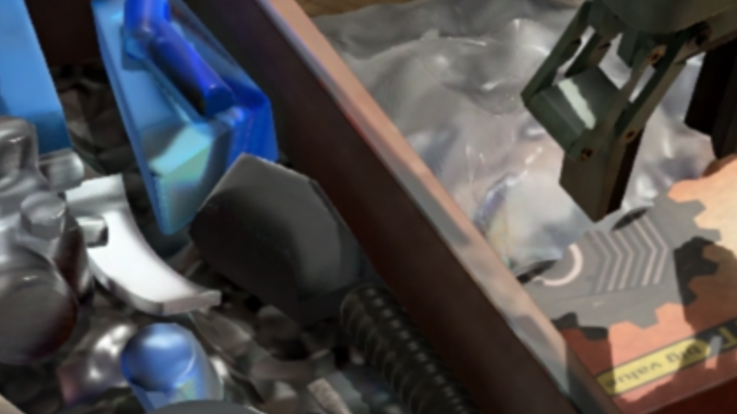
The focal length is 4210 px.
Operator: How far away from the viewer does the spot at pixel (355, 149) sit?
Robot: From where the picture was taken, the spot at pixel (355, 149) is about 1.53 m away.
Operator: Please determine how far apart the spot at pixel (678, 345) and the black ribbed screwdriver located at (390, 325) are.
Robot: Going straight from the spot at pixel (678, 345) to the black ribbed screwdriver located at (390, 325) covers 0.11 m.
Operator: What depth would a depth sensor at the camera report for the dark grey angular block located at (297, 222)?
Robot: Looking through the camera, the dark grey angular block located at (297, 222) is about 1.53 m away.
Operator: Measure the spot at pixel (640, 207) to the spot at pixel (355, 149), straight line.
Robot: The distance separating the spot at pixel (640, 207) and the spot at pixel (355, 149) is roughly 0.12 m.
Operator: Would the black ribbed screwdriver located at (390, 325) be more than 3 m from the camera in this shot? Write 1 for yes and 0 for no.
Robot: 0
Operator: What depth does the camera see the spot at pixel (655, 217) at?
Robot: The distance between the lens and the spot at pixel (655, 217) is 1.58 m.
